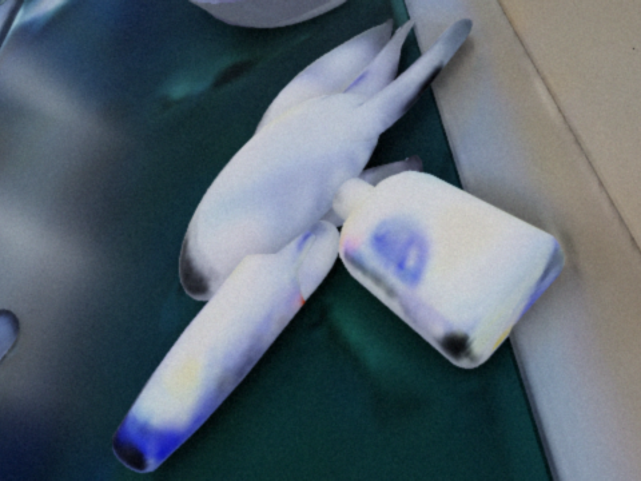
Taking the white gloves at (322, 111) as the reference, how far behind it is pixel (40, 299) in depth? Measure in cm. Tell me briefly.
Pixel (40, 299) sits 7.2cm further back.

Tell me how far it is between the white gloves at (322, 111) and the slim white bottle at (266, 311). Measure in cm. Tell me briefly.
I'd say 7.6cm.

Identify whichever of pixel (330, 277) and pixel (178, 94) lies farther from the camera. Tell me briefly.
Pixel (178, 94) lies farther out.

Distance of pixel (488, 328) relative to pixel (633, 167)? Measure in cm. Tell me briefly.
It's about 5.2cm.

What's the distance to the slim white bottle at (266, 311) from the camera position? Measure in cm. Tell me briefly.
It's 16.1cm away.

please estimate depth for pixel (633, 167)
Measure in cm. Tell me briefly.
Roughly 13.1cm from the viewpoint.

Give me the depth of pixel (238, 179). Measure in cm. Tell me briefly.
Its depth is about 18.4cm.

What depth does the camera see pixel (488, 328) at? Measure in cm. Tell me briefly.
I'd estimate 12.5cm.

